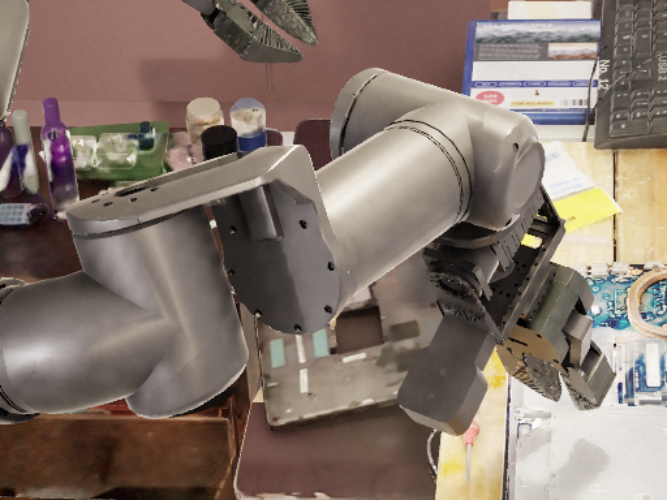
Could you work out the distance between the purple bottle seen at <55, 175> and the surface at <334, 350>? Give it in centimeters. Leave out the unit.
54
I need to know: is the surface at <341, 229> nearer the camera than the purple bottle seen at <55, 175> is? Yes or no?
yes
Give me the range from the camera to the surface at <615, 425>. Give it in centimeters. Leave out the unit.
183
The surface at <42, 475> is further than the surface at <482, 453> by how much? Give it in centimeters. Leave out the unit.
126
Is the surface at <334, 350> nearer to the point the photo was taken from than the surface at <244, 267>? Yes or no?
no
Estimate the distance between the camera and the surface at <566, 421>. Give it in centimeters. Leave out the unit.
183
